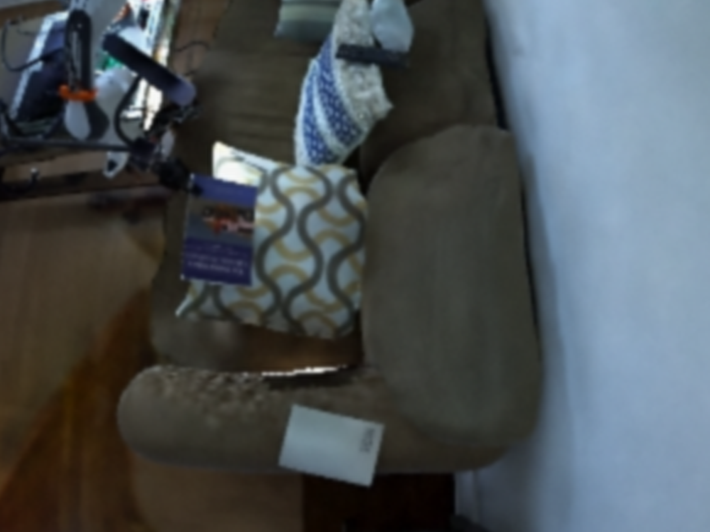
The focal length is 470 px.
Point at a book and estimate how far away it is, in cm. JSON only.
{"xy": [231, 231], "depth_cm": 101.8}
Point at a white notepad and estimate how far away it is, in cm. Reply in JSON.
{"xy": [312, 449], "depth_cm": 85.7}
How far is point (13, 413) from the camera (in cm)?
144.7
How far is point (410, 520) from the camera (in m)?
1.411
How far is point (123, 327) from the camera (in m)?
1.636
